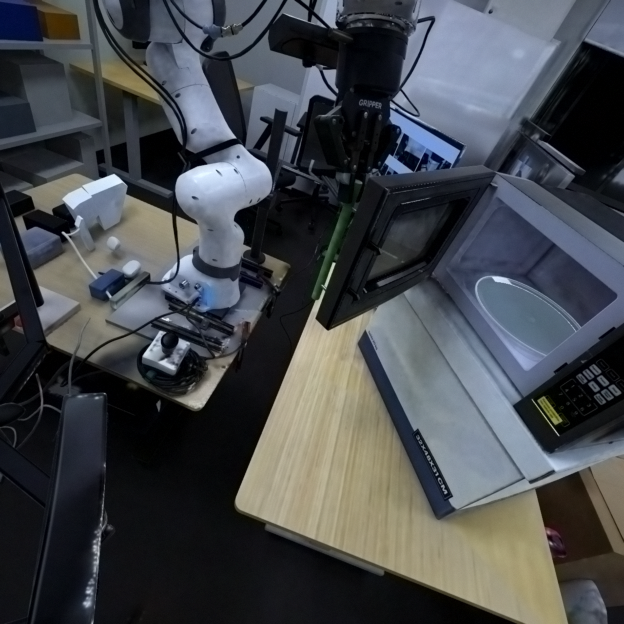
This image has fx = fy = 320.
(1) Let me know whether the glass turntable plate at (514, 312) is farther from the camera than 20 inches.
Solution: yes
(2) Let me know whether the dark blue box at (114, 276) is farther from the camera than 16 inches.
Solution: yes
(3) Let me know whether the spot at (596, 263) is farther from the camera than 10 inches.
Solution: yes
(4) Let me know whether the spot at (365, 601) is farther from the camera than 100 inches.
Solution: no
